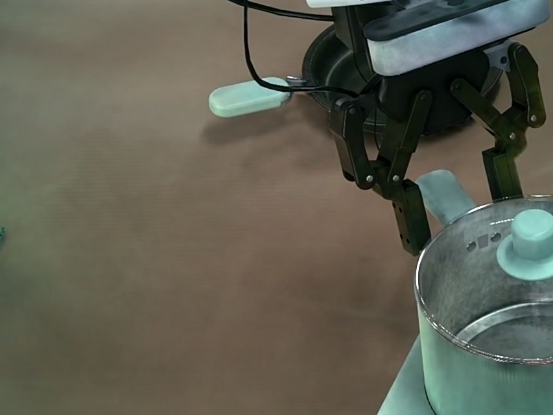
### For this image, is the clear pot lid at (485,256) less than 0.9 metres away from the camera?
No.

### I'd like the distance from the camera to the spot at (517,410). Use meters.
1.4 metres.

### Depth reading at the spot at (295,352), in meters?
1.6 metres.

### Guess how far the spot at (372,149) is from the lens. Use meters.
1.8 metres.

